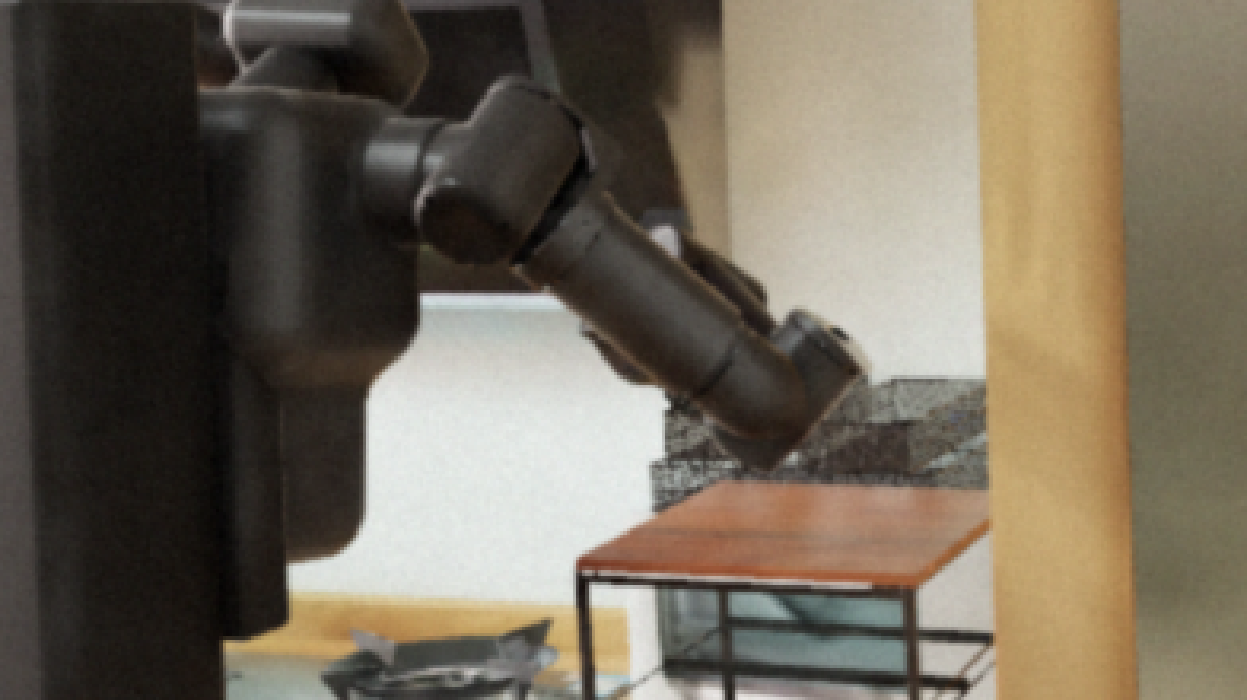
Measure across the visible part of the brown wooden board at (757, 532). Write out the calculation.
Actual size ~ 30.6 cm
Endpoints: (630, 528), (975, 540)
Size in pixels = sqrt((975 - 630)**2 + (540 - 528)**2) = 345 px
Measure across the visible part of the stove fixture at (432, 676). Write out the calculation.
Actual size ~ 21.5 cm
Endpoints: (324, 683), (543, 669)
Size in pixels = sqrt((543 - 324)**2 + (683 - 669)**2) = 219 px
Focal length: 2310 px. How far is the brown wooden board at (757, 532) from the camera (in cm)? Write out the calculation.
Depth = focal length * actual size / size in pixels = 2310 * 30.6 / 345 = 204.9 cm
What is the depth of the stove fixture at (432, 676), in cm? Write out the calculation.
Depth = focal length * actual size / size in pixels = 2310 * 21.5 / 219 = 226.8 cm
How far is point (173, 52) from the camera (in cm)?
166.7
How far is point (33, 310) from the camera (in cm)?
154.7
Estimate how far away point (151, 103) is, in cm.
164.5
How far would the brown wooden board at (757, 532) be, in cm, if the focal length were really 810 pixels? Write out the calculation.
Depth = focal length * actual size / size in pixels = 810 * 30.6 / 345 = 71.8 cm
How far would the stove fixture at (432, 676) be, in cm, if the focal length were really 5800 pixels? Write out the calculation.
Depth = focal length * actual size / size in pixels = 5800 * 21.5 / 219 = 569.4 cm
